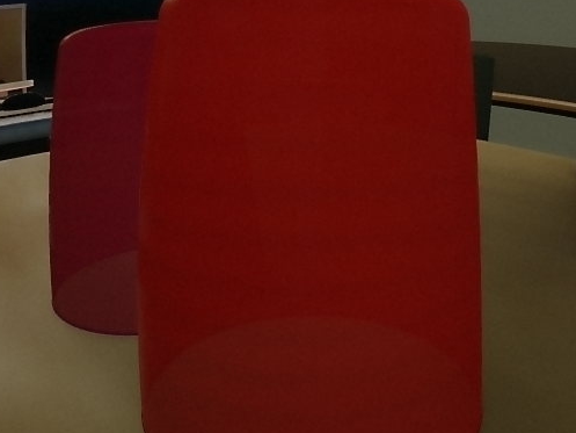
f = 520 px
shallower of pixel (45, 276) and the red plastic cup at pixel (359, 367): The red plastic cup at pixel (359, 367)
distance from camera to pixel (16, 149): 106.0 centimetres
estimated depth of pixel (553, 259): 18.9 centimetres
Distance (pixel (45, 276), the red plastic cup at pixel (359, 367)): 15.3 centimetres
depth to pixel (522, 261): 18.7 centimetres
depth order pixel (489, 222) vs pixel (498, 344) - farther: Pixel (489, 222)
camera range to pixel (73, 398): 11.0 centimetres
